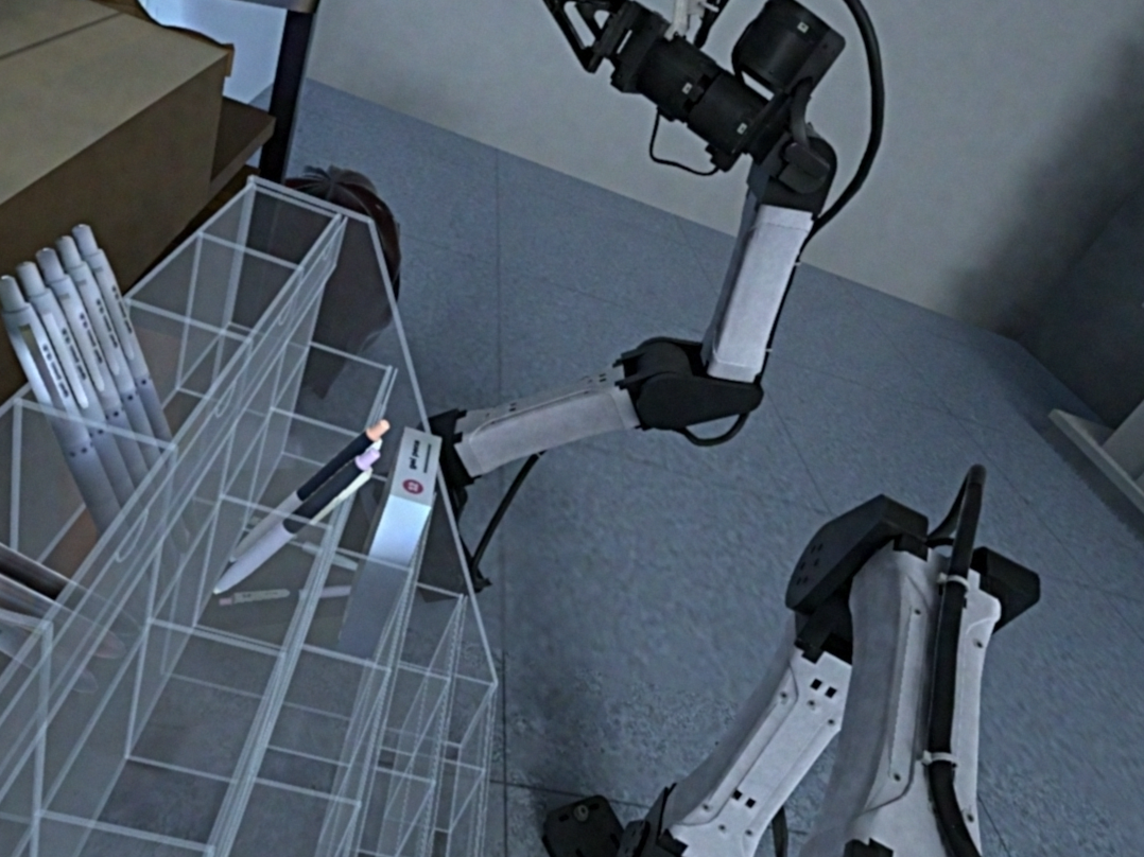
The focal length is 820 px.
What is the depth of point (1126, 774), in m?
1.12
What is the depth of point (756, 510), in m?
1.33
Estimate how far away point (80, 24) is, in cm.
50.6
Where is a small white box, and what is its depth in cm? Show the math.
Pixel: (393, 531)
Opposite edges: (385, 560), (429, 434)
Span in pixels = √((429 − 385)² + (560 − 434)²) = 133 px
Physical span ≈ 9.4 cm
Distance from the camera = focal length × physical span ÷ span in pixels = 820 × 9.4 ÷ 133 = 58.0 cm
